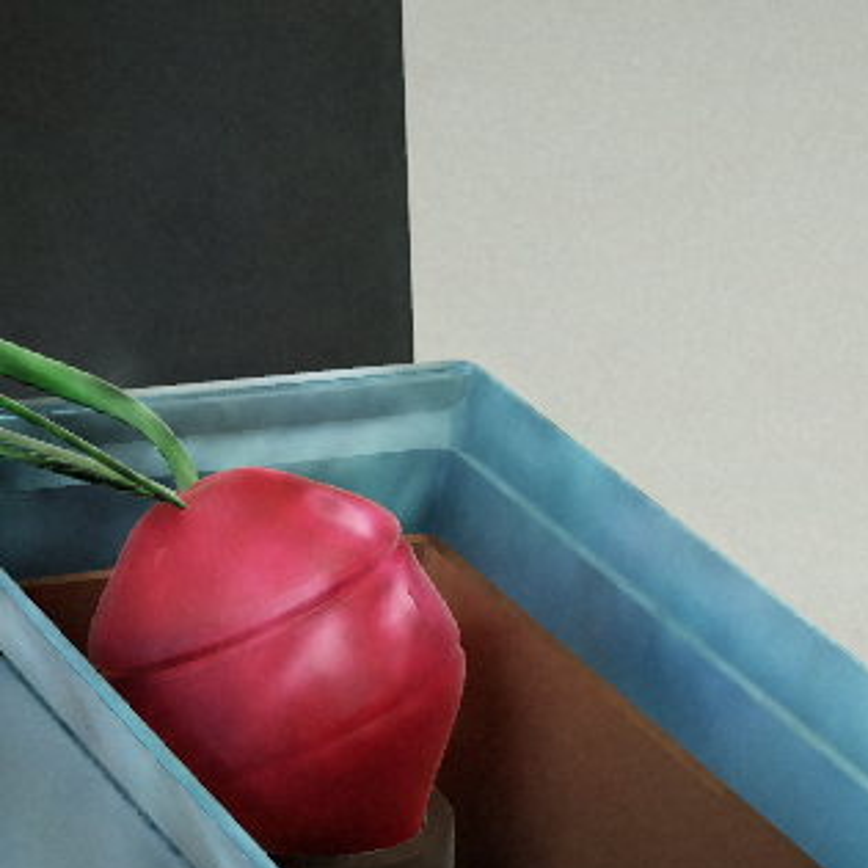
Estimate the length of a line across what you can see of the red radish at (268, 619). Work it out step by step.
Physical span ≈ 8.6 cm
Edge pixels: (13, 344), (429, 793)
Span in pixels = √((429 − 13)² + (793 − 344)²) = 612 px
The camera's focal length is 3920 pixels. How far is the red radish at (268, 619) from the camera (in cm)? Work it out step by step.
Depth = focal length × physical span ÷ span in pixels = 3920 × 8.6 ÷ 612 = 55.1 cm
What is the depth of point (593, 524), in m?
0.574
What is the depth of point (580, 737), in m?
0.565
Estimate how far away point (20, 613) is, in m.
0.512
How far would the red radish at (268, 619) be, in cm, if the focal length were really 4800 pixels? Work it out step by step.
Depth = focal length × physical span ÷ span in pixels = 4800 × 8.6 ÷ 612 = 67.5 cm
